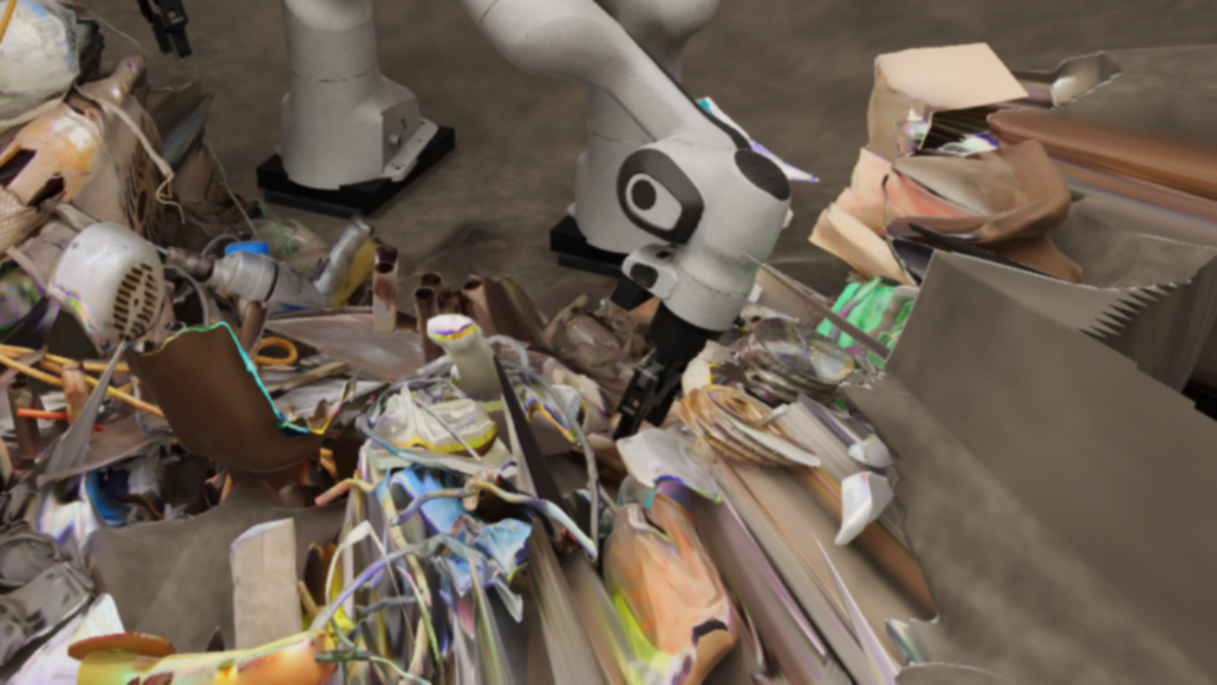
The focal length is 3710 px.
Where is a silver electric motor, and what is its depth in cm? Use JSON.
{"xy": [89, 254], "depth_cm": 403.0}
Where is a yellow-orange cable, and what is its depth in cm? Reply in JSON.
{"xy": [4, 355], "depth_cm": 391.4}
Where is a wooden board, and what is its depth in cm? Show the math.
Position in the image: (261, 620)
Edges: (233, 585), (297, 583)
Size in the image = sqrt((297 - 233)**2 + (585 - 583)**2) = 64 px
Physical size ~ 6.4 cm
Distance from the camera = focal length * physical size / size in the image = 3710 * 6.4 / 64 = 371.0 cm
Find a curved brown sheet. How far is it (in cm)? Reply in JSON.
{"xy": [265, 438], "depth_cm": 376.8}
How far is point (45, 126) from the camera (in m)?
4.176
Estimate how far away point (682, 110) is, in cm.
395.6
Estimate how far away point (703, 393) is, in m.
3.596
